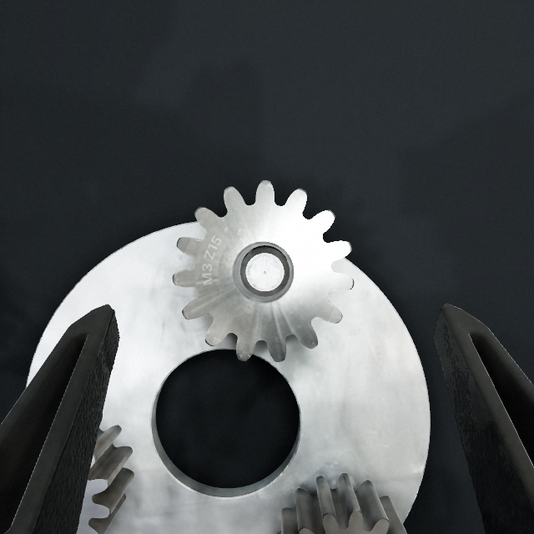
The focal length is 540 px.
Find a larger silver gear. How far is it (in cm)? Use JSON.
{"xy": [288, 313], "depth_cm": 14.9}
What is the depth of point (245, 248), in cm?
14.9
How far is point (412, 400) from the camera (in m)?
0.179
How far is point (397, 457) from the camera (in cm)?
17.9
